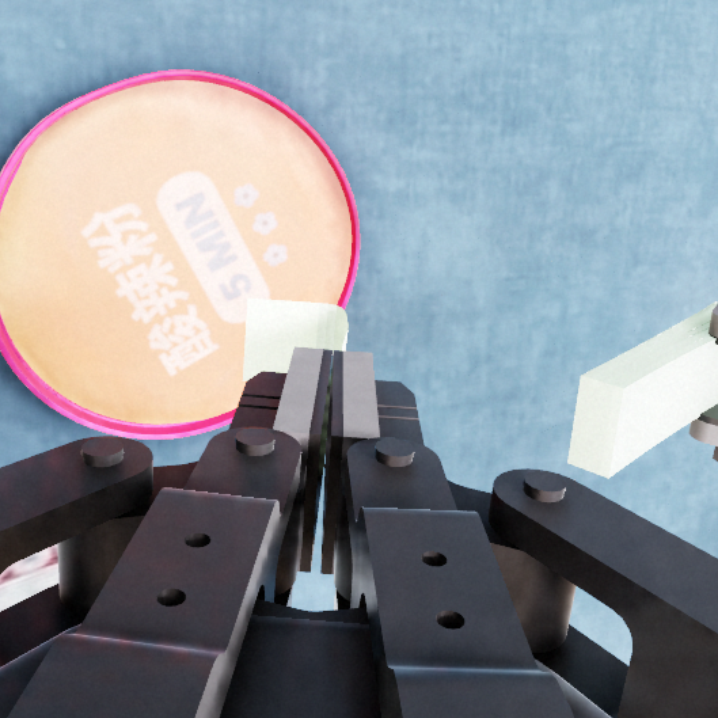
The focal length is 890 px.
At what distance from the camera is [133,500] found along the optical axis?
10.5cm

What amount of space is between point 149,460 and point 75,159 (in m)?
0.180

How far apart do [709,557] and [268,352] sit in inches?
4.33

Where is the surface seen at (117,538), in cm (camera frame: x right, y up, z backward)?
(-2.9, -2.1, -10.5)

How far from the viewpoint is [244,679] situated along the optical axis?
0.248ft

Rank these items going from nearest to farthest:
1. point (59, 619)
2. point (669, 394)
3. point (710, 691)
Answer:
point (710, 691) < point (59, 619) < point (669, 394)

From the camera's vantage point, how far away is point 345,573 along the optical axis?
0.381ft

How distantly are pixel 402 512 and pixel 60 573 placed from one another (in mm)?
46

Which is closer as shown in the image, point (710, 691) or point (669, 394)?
point (710, 691)

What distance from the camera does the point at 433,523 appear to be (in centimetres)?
9.0

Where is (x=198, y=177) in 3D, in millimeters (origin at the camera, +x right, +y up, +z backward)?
(-50, 57, -277)

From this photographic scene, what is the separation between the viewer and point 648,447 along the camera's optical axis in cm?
19.4

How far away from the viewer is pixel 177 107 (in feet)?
0.877

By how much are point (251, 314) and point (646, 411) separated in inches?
3.32

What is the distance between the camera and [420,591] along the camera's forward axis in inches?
3.13

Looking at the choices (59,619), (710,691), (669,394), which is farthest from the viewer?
(669,394)

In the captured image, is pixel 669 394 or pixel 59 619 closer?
pixel 59 619

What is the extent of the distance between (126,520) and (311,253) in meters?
0.202

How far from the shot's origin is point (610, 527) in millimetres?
103

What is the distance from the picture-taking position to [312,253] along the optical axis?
0.299 m

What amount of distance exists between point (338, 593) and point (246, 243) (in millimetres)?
188

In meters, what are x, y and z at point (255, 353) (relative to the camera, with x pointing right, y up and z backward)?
(-0.022, 0.001, -0.189)
